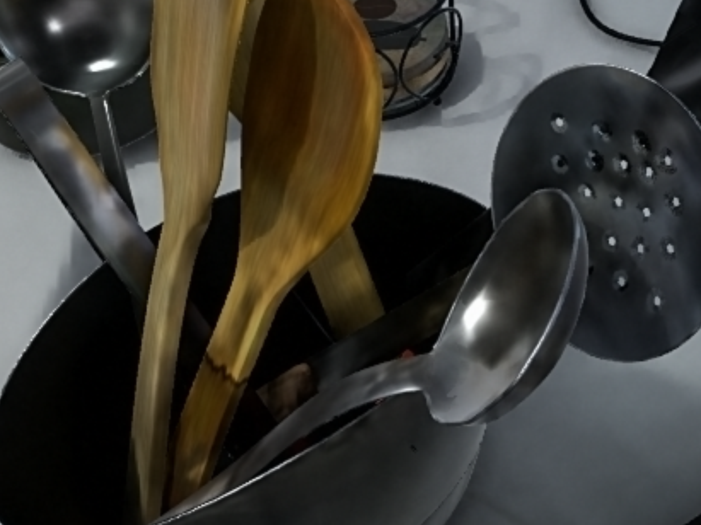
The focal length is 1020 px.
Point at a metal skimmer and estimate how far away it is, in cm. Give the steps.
Position in the image: (695, 288)
Edges: (537, 83), (697, 331)
Apparent size = √((697 - 537)² + (331 - 83)²) = 295 px
Actual size ≈ 8.4 cm
Distance from the camera = focal length · actual size / apparent size = 1020 · 8.4 / 295 = 29.0 cm
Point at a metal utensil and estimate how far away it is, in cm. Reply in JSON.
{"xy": [463, 386], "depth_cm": 29.4}
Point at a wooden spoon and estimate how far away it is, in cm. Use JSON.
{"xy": [287, 193], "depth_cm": 31.0}
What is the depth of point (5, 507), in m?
0.356
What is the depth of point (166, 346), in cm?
36.2
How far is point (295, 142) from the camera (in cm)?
30.5
